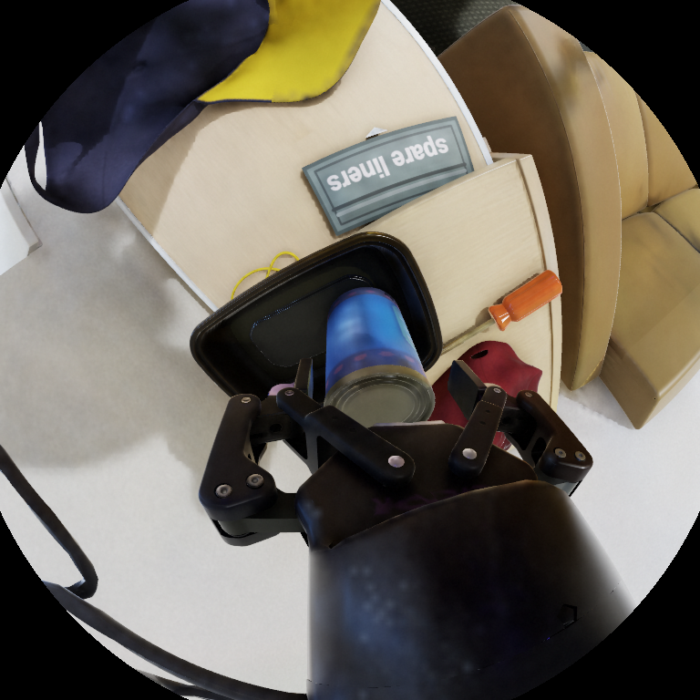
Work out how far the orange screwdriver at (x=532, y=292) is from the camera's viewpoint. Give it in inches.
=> 8.6
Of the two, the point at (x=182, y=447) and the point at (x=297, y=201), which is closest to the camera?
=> point at (x=297, y=201)
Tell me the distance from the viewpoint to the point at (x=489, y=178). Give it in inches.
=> 6.9
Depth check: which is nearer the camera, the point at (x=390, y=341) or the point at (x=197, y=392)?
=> point at (x=390, y=341)
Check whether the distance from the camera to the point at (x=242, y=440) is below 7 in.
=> yes
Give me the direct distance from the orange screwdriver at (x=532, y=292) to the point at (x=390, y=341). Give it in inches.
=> 6.8
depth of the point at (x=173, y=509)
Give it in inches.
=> 8.5
